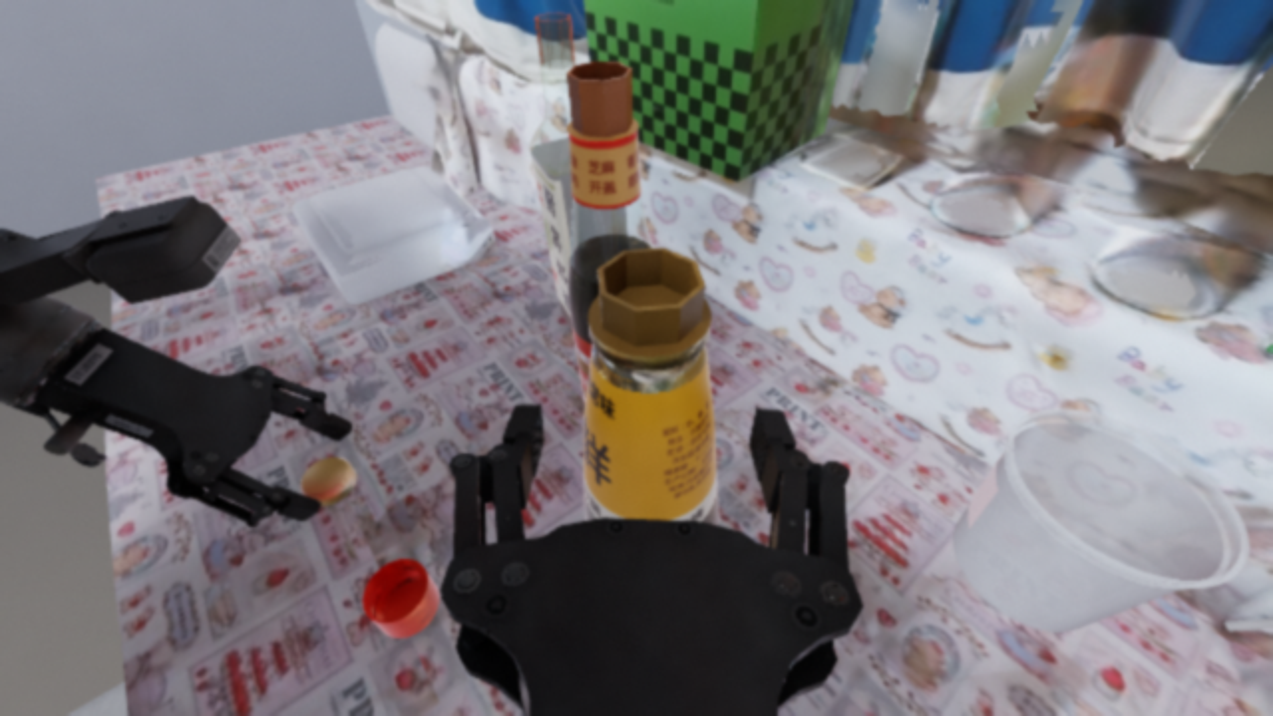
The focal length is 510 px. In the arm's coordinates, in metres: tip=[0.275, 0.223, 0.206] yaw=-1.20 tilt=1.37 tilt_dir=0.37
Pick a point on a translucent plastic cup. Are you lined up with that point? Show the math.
Translucent plastic cup: pixel (1049, 534)
Where the gripper would land if lowered straight down: (640, 619)
Offset right in the image ≈ 0.207 m
Offset up in the image ≈ 0.015 m
Image right, in the arm's axes = (cos(yaw), sin(yaw)) = (cos(-1.20), sin(-1.20)) = (0.362, -0.932)
Image up, in the arm's axes = (-sin(yaw), cos(yaw)) = (0.932, 0.362)
Move = offset right × image right + offset up × image up = 0.207 × (0.362, -0.932) + 0.015 × (0.932, 0.362) = (0.089, -0.187) m
Goal = tip + move = (0.275, 0.223) + (0.089, -0.187) = (0.364, 0.036) m
Length of the move = √(0.089² + (-0.187)²) = 0.207 m
Lined up (within 0.02 m)? 0.207 ≥ 0.02, so no
